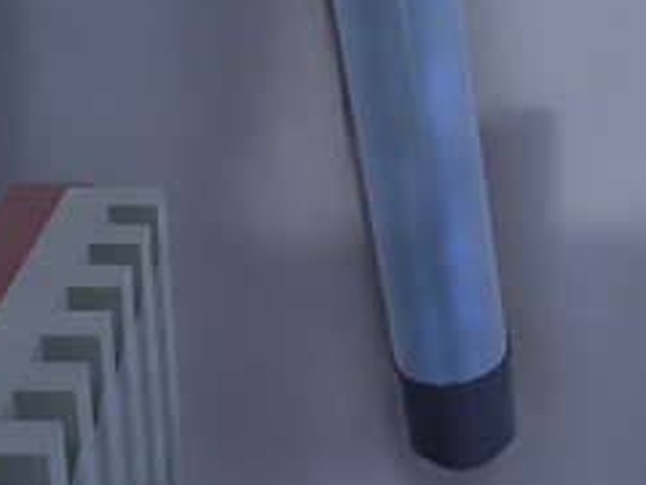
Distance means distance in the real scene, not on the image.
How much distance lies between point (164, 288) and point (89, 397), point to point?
1.5 cm
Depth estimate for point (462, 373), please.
12.6 cm
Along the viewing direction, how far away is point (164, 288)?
7.2 cm
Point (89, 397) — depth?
5.7 cm
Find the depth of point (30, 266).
6.4 cm
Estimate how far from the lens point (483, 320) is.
12.5 cm
